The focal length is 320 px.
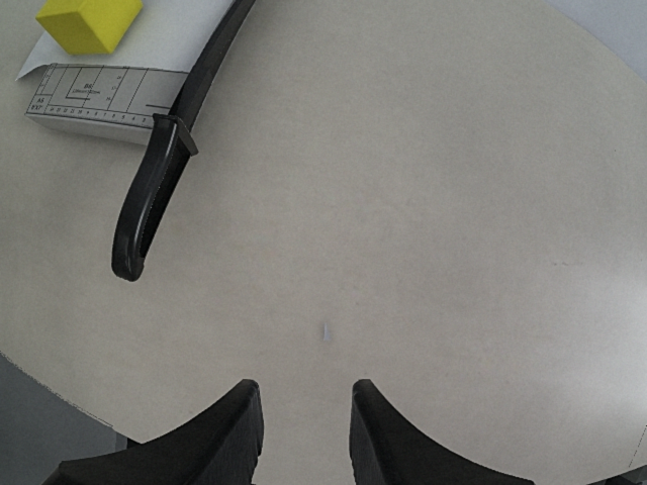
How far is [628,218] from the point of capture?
0.261 meters

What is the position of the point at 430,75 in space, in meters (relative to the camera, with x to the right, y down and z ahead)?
(0.099, -0.155, 0.255)

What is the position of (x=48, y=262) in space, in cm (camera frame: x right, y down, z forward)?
(-25.3, 1.8, 21.4)

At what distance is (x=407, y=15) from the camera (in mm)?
262

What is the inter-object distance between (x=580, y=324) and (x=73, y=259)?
19.17 inches

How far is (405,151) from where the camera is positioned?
0.802 feet

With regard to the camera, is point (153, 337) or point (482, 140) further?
point (482, 140)

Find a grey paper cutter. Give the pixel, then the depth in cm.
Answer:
(120, 100), 19.2 cm

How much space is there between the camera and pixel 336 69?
0.248m

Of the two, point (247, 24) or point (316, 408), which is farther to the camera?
point (247, 24)

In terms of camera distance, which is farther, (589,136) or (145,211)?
(589,136)

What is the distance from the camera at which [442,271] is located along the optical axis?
0.236 meters

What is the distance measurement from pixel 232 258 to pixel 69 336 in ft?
0.573

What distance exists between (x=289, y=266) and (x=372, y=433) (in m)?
0.174

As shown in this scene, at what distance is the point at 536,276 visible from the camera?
0.242 meters

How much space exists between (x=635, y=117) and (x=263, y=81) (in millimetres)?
523

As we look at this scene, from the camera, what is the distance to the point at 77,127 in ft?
0.673

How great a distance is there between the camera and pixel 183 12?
202mm
